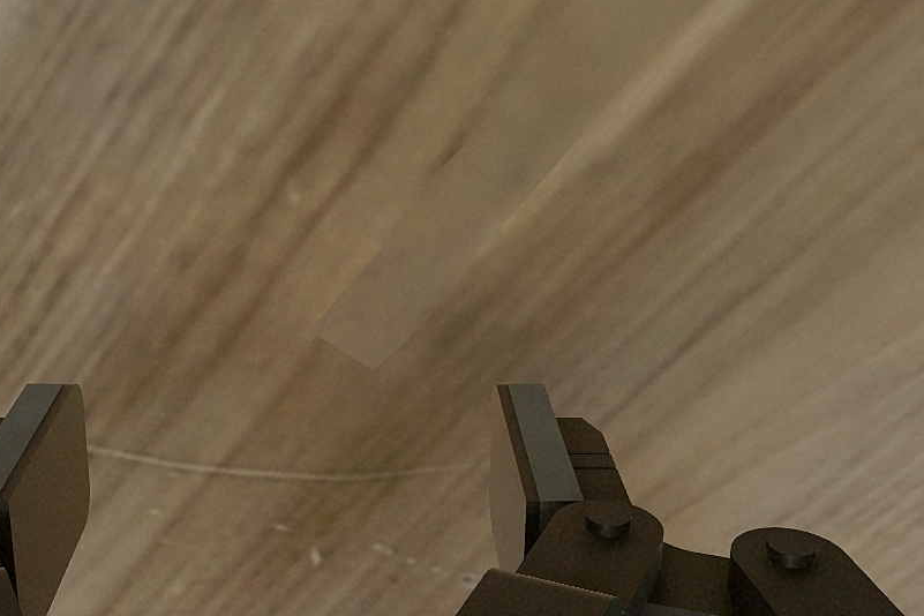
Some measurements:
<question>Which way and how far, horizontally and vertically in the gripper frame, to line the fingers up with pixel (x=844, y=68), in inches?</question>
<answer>4.0 inches right / 1.6 inches up.</answer>
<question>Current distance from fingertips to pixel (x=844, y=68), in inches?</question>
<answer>Roughly 5.4 inches.</answer>
